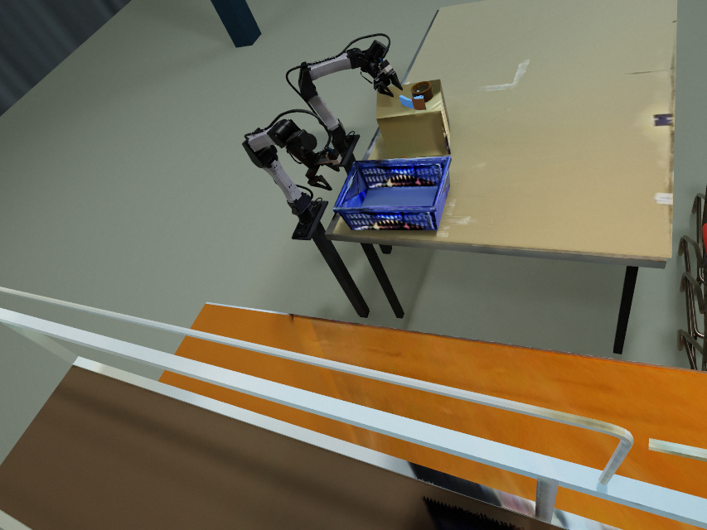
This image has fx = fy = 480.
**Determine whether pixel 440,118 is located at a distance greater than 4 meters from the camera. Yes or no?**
no

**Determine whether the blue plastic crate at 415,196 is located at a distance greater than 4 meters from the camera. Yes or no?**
no

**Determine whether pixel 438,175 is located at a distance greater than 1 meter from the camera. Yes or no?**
yes

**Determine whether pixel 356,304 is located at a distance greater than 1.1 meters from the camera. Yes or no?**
yes

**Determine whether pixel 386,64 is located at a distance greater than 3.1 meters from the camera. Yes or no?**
no

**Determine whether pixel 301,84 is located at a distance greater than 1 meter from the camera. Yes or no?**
yes

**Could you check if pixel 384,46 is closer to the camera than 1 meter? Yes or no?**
no

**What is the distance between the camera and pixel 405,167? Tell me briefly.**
Pixel 405,167 sits 1.98 meters from the camera.

